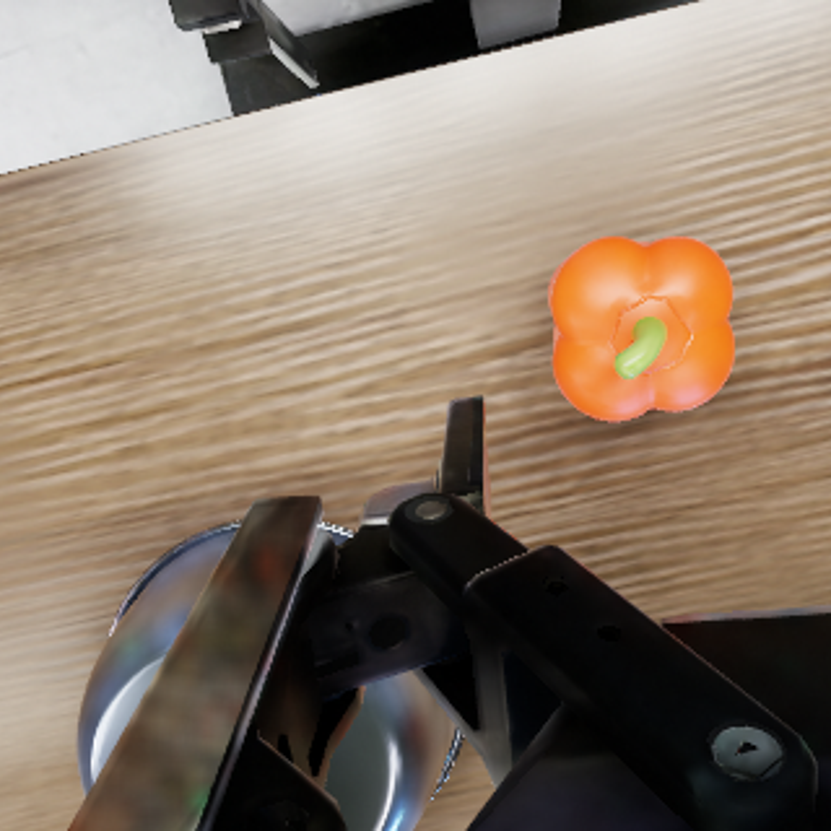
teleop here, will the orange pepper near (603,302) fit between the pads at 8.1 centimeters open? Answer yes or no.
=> Yes
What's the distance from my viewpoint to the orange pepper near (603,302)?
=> ~20.6 centimeters
